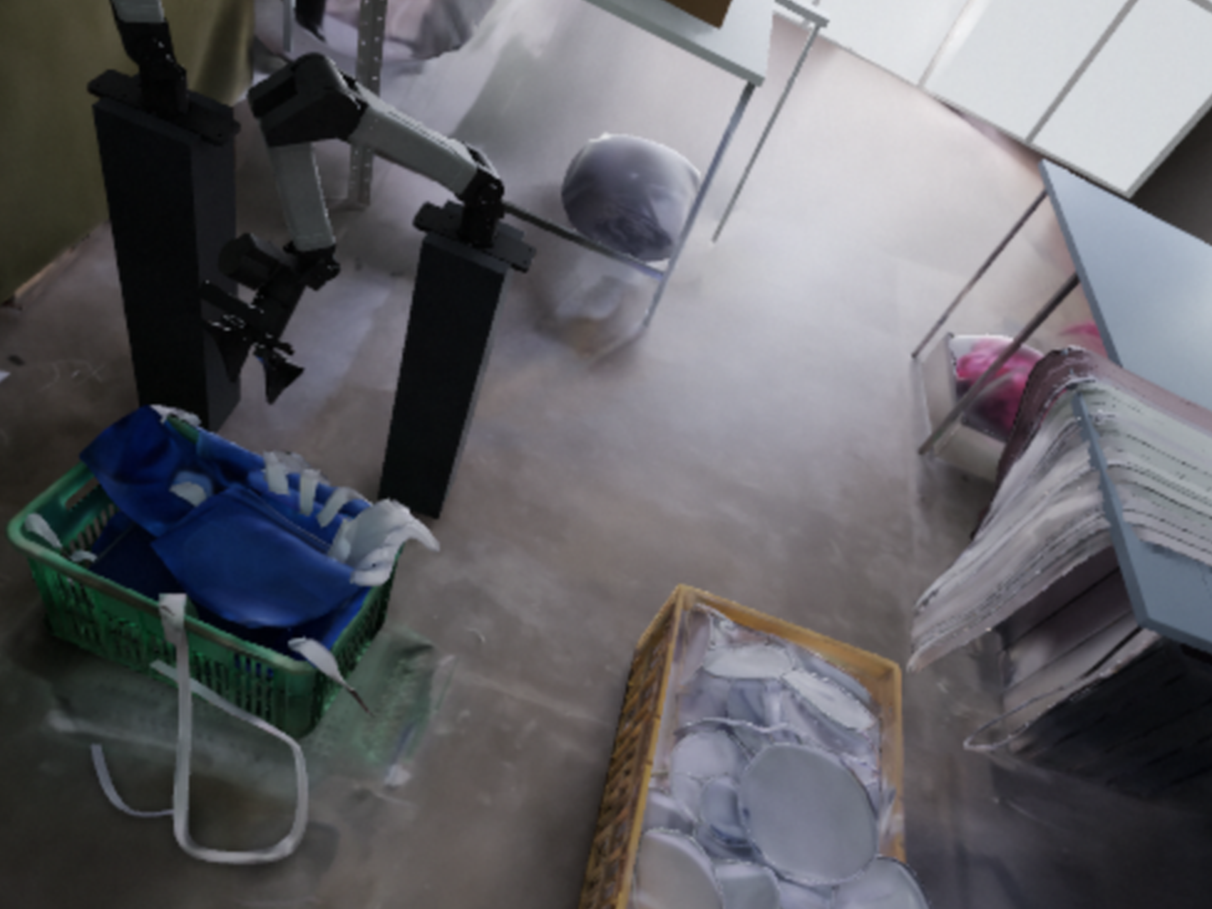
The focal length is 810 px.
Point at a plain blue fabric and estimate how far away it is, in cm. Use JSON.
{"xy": [264, 555], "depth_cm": 137.8}
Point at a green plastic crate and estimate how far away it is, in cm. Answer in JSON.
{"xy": [36, 550], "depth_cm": 122.1}
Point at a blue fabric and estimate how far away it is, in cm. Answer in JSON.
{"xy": [291, 505], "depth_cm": 146.4}
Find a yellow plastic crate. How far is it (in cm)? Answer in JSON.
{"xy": [629, 766], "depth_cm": 152.5}
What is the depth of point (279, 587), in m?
1.36
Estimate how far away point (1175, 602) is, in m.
1.37
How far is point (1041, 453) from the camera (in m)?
1.76
